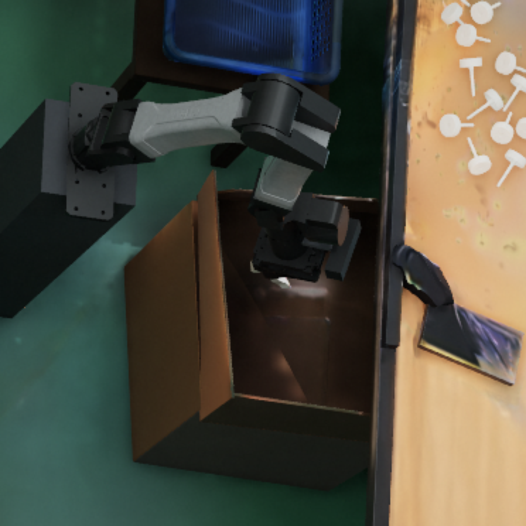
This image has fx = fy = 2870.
0.1 m: is the flat rectangular box @ [494, 354] wider than that?
No.
how long is the flat rectangular box @ [494, 354]
Measure in meters.
0.16 m.
What's the straight distance from the carton @ [153, 348] over to the flat rectangular box @ [494, 354]? Measure in meters.
0.61 m.
If I'm looking through this camera, how far away is the flat rectangular box @ [494, 354]? Measure in meters.
4.24 m.
